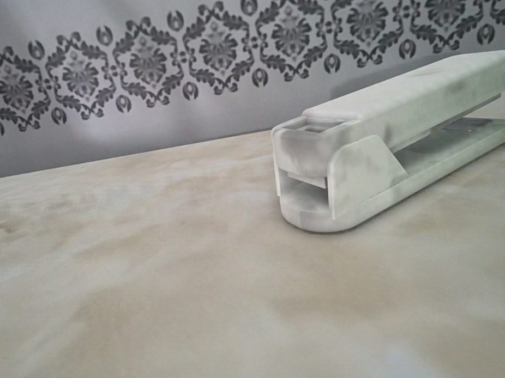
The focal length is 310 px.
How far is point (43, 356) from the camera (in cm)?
7.5
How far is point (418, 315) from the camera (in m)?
0.07
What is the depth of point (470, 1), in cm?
23.9
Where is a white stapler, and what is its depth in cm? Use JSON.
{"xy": [341, 152], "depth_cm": 9.1}
